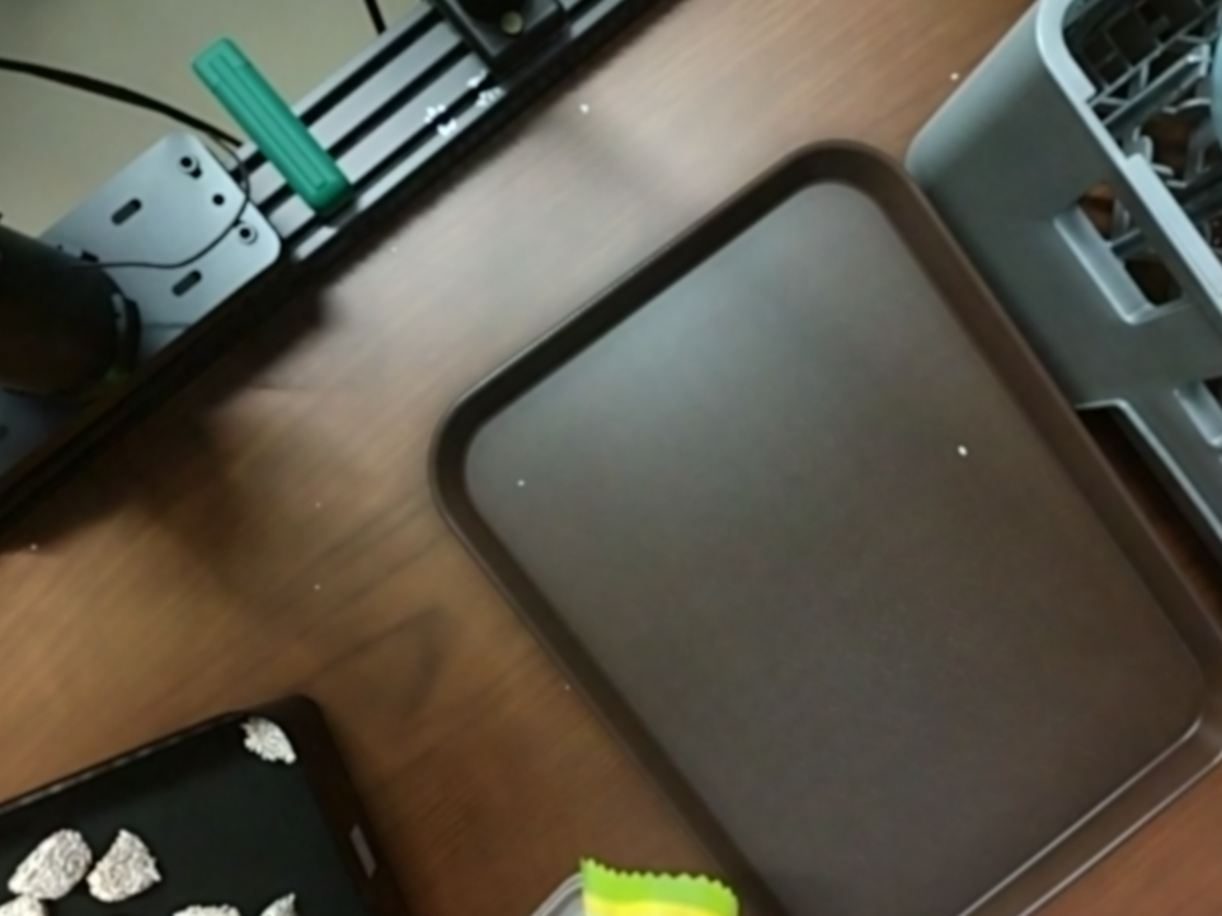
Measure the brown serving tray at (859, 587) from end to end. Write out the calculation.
Physical size ≈ 41.7 cm
Endpoints: (621, 275), (1077, 882)
Size in pixels = √((1077 - 621)² + (882 - 275)²) = 759 px
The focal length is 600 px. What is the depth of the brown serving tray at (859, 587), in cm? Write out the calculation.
Depth = focal length · physical size / size in pixels = 600 · 41.7 / 759 = 33.0 cm
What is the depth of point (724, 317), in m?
0.322
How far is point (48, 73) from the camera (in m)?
0.218
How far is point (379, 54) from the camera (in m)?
0.294
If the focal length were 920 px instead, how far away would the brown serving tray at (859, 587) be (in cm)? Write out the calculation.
Depth = focal length · physical size / size in pixels = 920 · 41.7 / 759 = 50.5 cm
